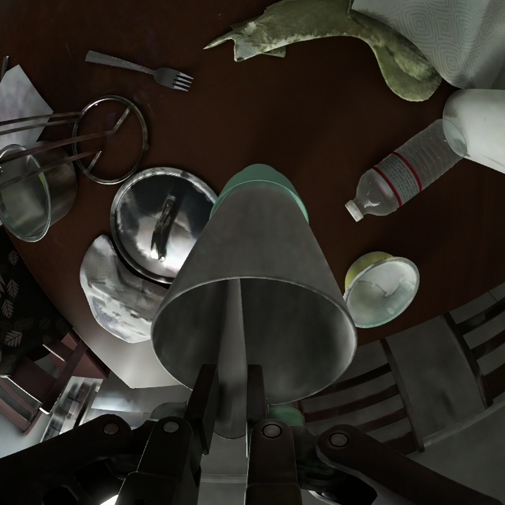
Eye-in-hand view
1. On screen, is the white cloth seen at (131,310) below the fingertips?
Nope
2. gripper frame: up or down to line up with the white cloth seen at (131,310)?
Down
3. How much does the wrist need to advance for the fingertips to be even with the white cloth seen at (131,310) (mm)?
288 millimetres
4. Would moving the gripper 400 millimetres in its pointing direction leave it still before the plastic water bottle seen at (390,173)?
Nope
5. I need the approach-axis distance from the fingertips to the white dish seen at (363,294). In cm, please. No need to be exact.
28 centimetres
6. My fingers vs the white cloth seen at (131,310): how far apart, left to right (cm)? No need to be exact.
20 centimetres left
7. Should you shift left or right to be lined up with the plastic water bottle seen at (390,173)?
Right
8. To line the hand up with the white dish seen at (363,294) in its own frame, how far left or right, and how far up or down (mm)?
191 millimetres right and 53 millimetres down
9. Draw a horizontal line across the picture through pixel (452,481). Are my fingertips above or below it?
Above
